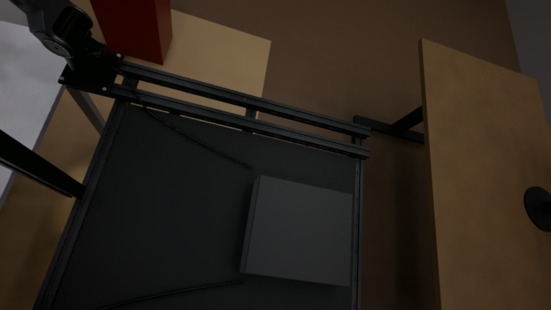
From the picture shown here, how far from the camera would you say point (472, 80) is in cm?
140.7

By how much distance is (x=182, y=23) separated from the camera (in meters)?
1.943

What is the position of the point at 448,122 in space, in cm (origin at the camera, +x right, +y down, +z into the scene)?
(76.6, -14.5, 126.6)

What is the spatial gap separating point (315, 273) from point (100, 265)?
474 millimetres

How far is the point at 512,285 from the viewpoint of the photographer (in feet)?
3.542

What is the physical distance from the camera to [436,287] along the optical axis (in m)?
1.007

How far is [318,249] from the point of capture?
2.249ft

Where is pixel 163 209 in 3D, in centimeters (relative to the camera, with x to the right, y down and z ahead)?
(-26.9, 13.0, 68.3)

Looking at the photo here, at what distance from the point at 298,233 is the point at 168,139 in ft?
1.333

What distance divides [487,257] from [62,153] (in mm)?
2000

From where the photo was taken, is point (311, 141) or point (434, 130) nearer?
point (311, 141)

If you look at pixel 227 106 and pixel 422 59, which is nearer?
pixel 422 59

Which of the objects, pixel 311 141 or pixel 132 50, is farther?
pixel 132 50

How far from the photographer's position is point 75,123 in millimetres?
1549

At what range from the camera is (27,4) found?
518 mm

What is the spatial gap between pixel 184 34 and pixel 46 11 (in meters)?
1.496

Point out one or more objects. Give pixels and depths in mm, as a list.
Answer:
- black wire [118, 304]: 594 mm

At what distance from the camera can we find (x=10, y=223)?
132.9cm
